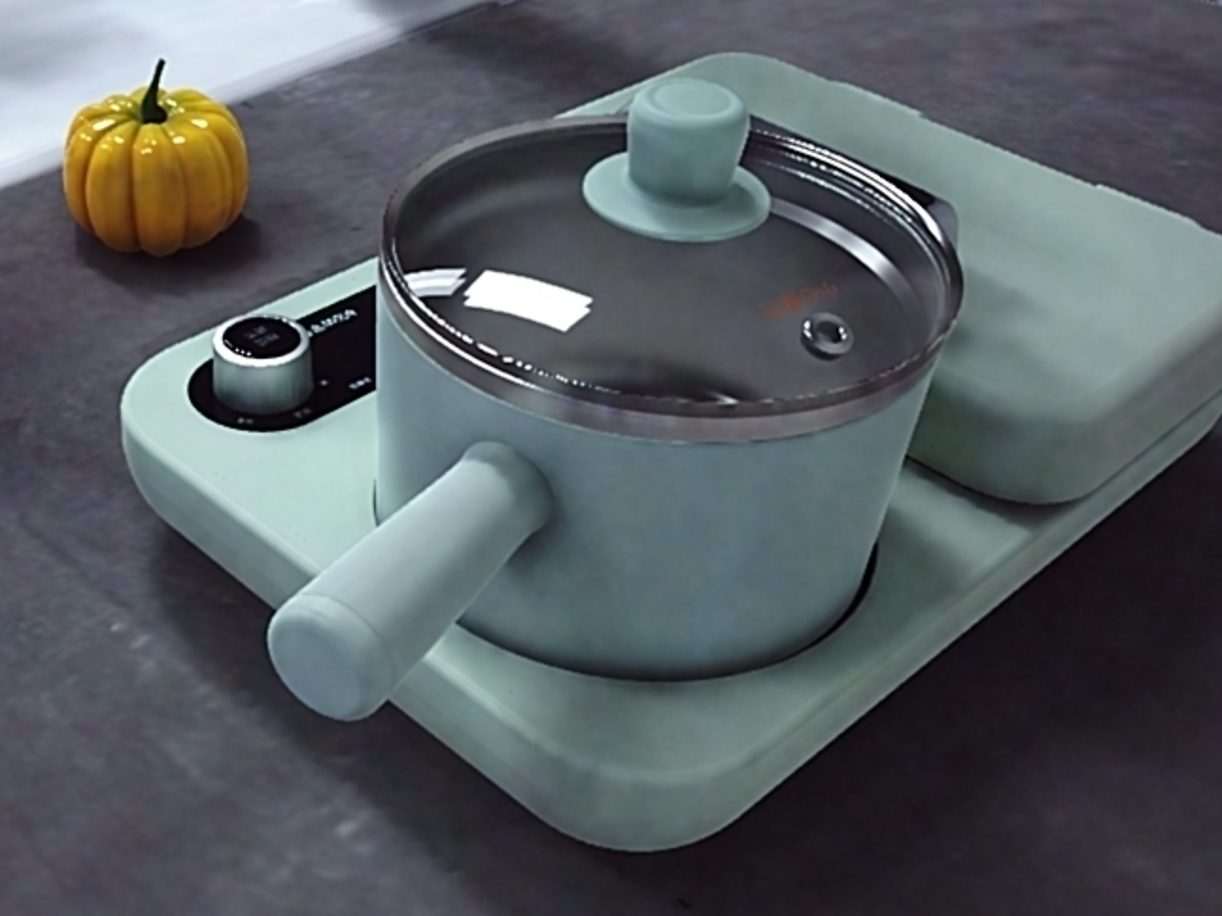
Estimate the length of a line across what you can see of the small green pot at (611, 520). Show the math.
Real size ≈ 14.1 cm
Opposite edges: (375, 480), (862, 578)
Size in pixels = √((862 - 375)² + (578 - 480)²) = 497 px
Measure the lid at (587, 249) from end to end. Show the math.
Real size ≈ 15.7 cm
Opposite edges: (381, 249), (953, 249)
Size in pixels = 953 - 381 = 572 px
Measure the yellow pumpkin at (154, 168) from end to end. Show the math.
Real size ≈ 8.4 cm
Opposite edges: (75, 219), (234, 117)
Size in pixels = √((234 - 75)² + (219 - 117)²) = 189 px
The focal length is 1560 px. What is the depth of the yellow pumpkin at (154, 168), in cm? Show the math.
Distance from the camera = focal length · real size / size in pixels = 1560 · 8.4 / 189 = 69.3 cm
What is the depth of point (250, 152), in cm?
78.4
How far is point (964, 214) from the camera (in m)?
0.569
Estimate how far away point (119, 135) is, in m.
0.673
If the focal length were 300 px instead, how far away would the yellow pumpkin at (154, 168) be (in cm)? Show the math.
Distance from the camera = focal length · real size / size in pixels = 300 · 8.4 / 189 = 13.3 cm
